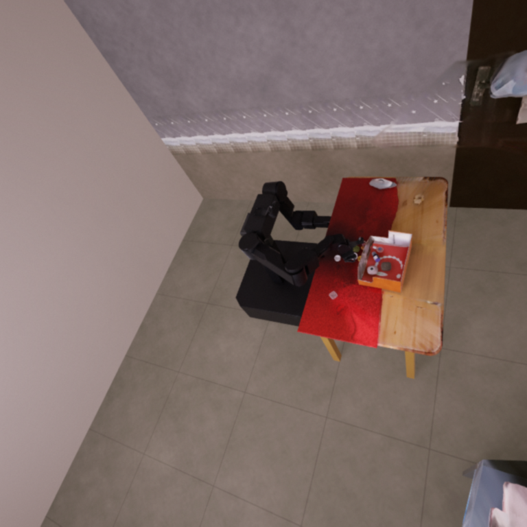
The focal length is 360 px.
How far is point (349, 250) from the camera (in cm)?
192.0
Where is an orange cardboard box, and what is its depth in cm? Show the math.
Position in the image: (399, 237)
Edge pixels: (378, 288), (389, 230)
Span in the image = sqrt((389 - 378)**2 + (288 - 230)**2) = 59 px
Actual span ~ 31.1 cm
Distance from the camera = focal length * actual span / span in the image = 360 * 31.1 / 59 = 189.8 cm
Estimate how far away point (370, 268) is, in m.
1.915
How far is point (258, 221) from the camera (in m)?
2.032
